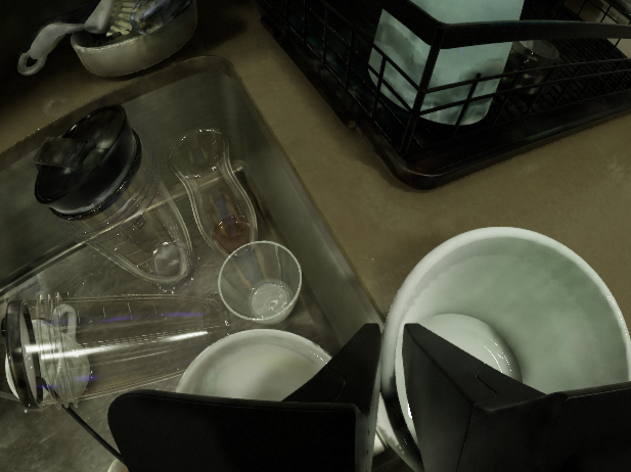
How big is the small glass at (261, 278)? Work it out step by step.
Actual size ≈ 7.6 cm
Edges: (242, 317), (279, 244)
Size in the image = √((279 - 242)² + (317 - 244)²) = 82 px
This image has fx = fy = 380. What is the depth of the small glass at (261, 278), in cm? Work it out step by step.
Depth = focal length × actual size / size in the image = 380 × 7.6 / 82 = 35.2 cm
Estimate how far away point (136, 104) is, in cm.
30.6
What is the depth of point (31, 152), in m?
0.266
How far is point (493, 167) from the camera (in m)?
0.264
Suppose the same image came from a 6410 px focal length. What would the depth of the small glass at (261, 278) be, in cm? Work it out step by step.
Depth = focal length × actual size / size in the image = 6410 × 7.6 / 82 = 594.1 cm
